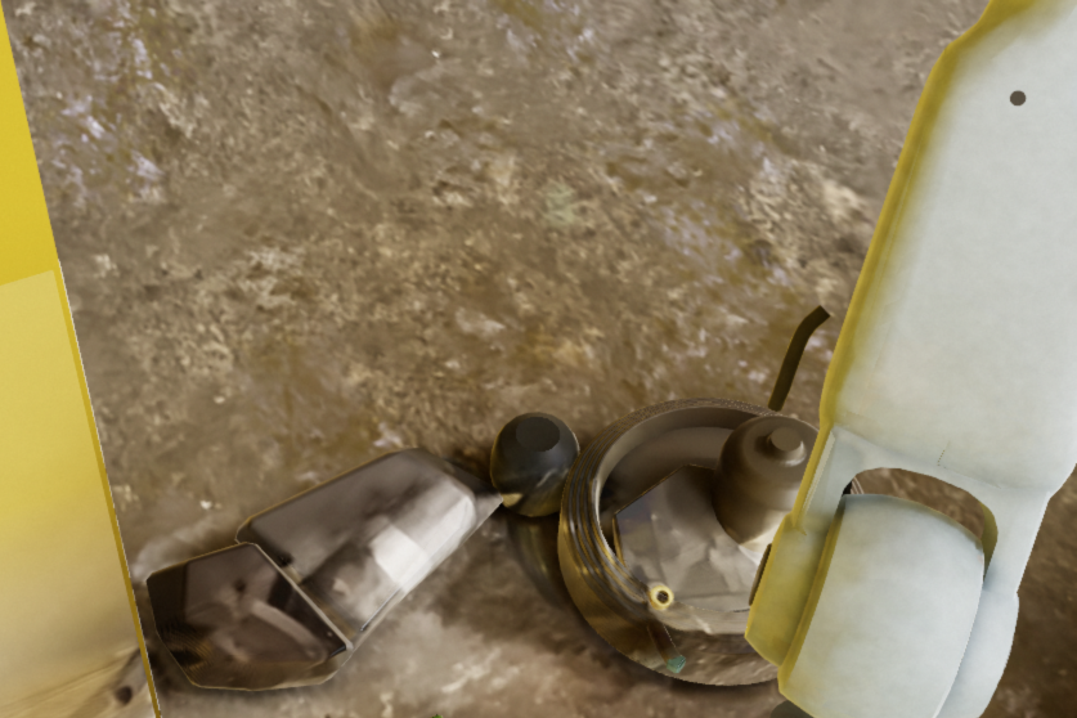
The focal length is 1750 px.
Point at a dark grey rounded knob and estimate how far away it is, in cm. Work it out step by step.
Pixel: (547, 461)
Opposite edges: (514, 512), (548, 414)
Span in pixels = √((548 − 514)² + (512 − 414)²) = 104 px
Physical span ≈ 7.6 cm
Depth = focal length × physical span ÷ span in pixels = 1750 × 7.6 ÷ 104 = 127.9 cm
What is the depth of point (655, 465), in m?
1.249
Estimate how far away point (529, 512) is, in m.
1.274
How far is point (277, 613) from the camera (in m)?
1.153
